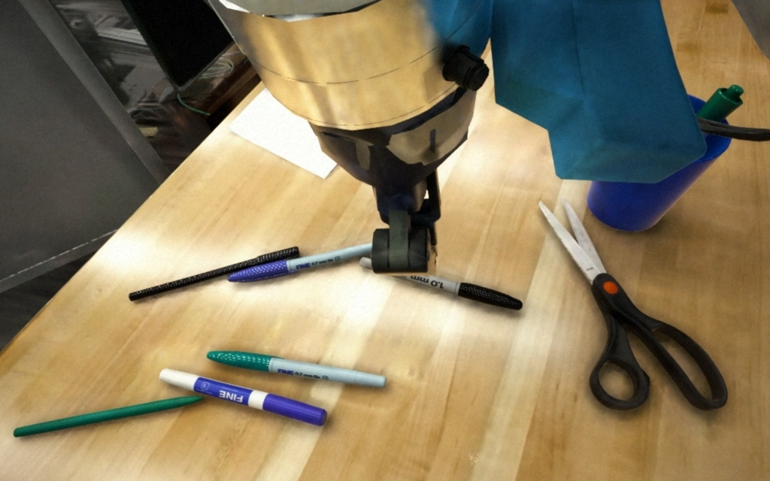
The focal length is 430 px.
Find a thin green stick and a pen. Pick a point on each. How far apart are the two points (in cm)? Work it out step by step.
Thin green stick: pixel (175, 404), depth ~ 32.0 cm
Pen: pixel (310, 259), depth ~ 37.8 cm
Gap across the image ~ 13.8 cm
Depth gap = 37.8 - 32.0 = 5.8 cm
Straight-line distance = sqrt(gap across the image**2 + depth gap**2) = sqrt(13.8**2 + 5.8**2) = 15.0 cm
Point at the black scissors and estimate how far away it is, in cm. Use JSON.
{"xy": [618, 307], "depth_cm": 32.6}
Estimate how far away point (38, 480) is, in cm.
30.4
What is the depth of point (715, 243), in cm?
36.7
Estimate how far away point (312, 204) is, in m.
0.429
